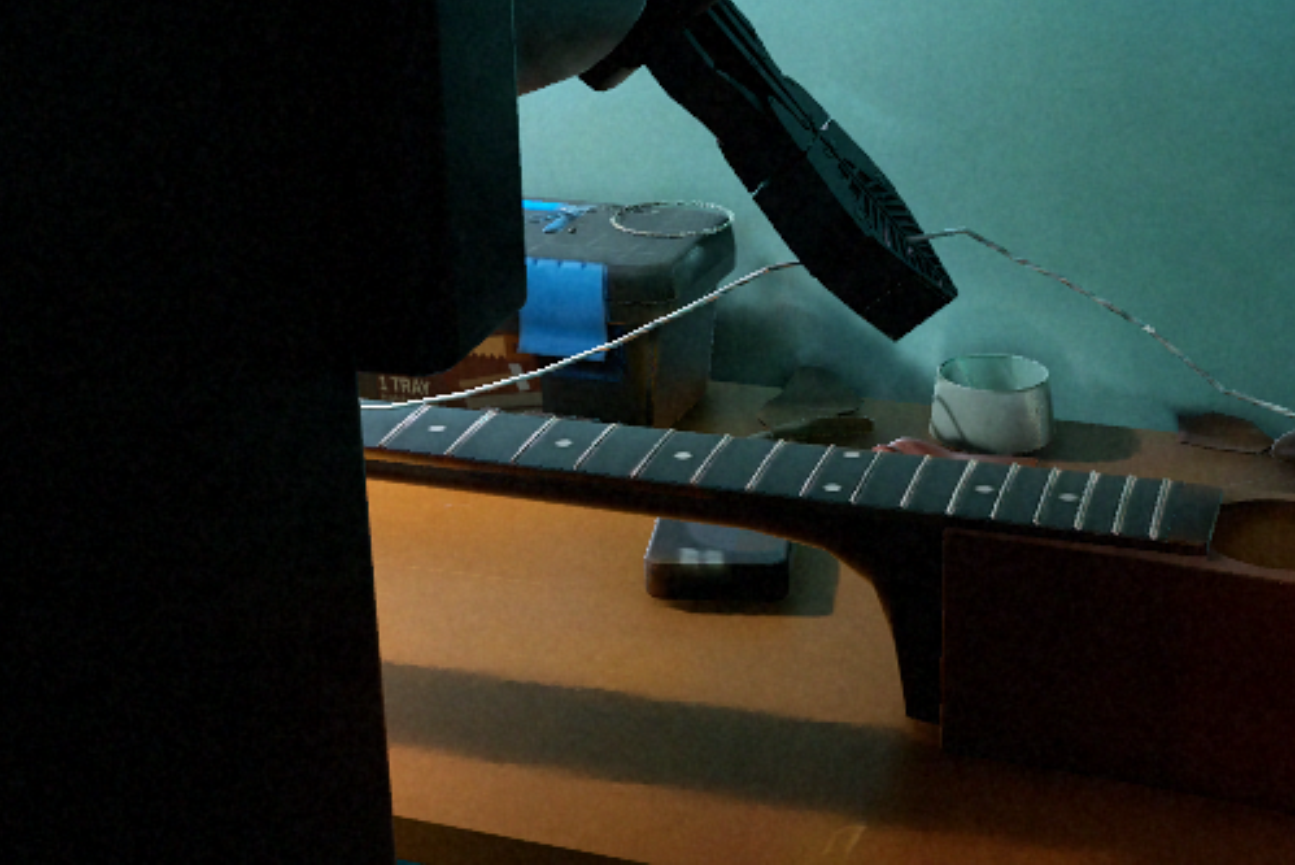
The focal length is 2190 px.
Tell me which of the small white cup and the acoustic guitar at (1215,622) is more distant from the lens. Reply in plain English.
The small white cup is deeper.
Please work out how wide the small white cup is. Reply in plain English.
The small white cup: about 60 millimetres.
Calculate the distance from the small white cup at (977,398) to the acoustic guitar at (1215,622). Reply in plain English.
Roughly 327 millimetres in a straight line.
